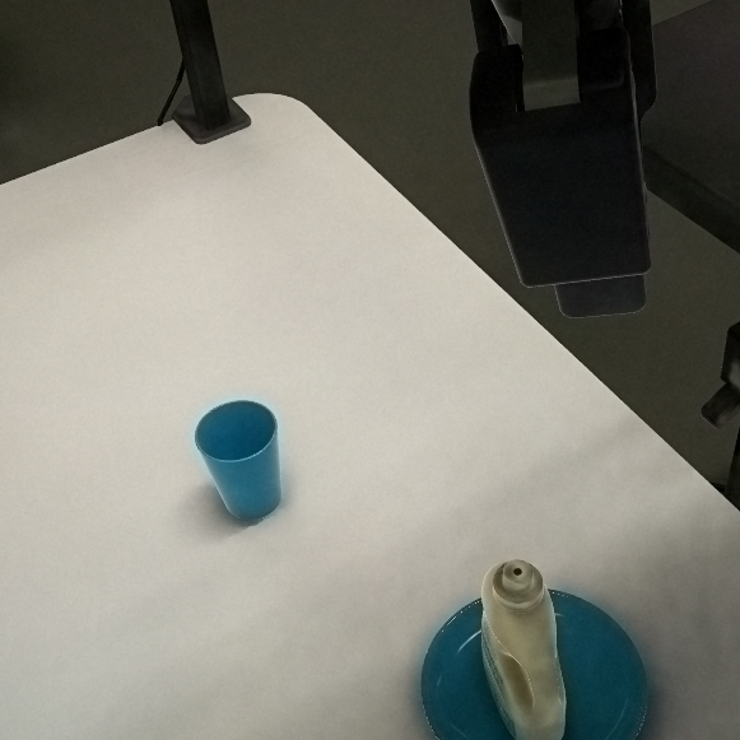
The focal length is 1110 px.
<question>Depth reading at point <471, 231>?
(A) 0.266 m (B) 0.501 m (C) 0.943 m (D) 1.776 m</question>
<answer>D</answer>
<question>Kindly provide the distance between the cream soap bottle located at <539, 712> and the small blue cup located at <226, 447>.
(A) 0.223 m (B) 0.111 m</question>
<answer>A</answer>
<question>Nearer to camera: the small blue cup located at <226, 447>, or the cream soap bottle located at <539, 712>?
(A) the cream soap bottle (B) the small blue cup</question>
<answer>A</answer>
<question>Which is at a greater distance from the camera, point <306, 734> or point <550, 426>?
(A) point <306, 734> (B) point <550, 426></question>
<answer>B</answer>
